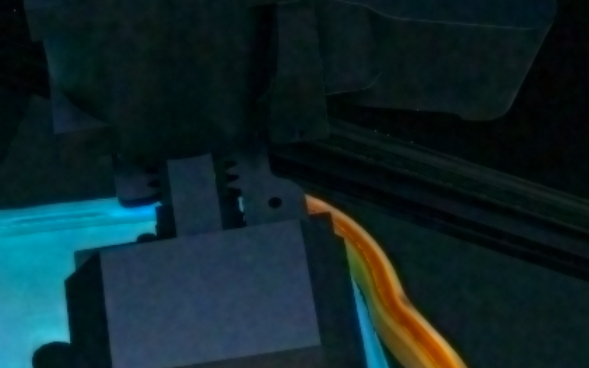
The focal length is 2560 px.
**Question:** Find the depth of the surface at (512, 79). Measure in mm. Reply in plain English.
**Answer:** The estimated depth of the surface at (512, 79) from the camera is 572mm.

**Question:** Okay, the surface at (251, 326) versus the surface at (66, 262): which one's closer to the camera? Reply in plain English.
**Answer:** From the camera's viewpoint, the closer of the surface at (251, 326) and the surface at (66, 262) is the surface at (251, 326).

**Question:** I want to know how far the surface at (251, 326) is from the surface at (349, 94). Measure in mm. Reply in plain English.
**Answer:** Taking depth into account, the surface at (251, 326) and the surface at (349, 94) are 64mm apart.

